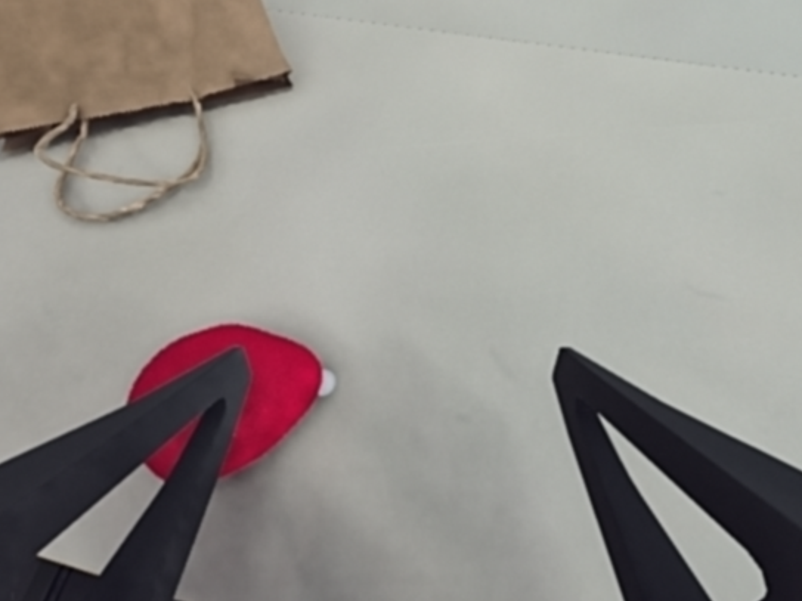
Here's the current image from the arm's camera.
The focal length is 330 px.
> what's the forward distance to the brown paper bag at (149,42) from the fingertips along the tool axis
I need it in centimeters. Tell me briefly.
Around 20.8 cm to go.
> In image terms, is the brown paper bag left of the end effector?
Yep.
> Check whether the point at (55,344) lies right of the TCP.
Nope.
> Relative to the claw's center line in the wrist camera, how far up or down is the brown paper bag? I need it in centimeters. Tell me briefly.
Should be 10.7 cm up.
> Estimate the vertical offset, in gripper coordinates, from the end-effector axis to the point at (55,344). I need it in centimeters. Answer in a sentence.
It's 4.3 cm down in the gripper's frame.
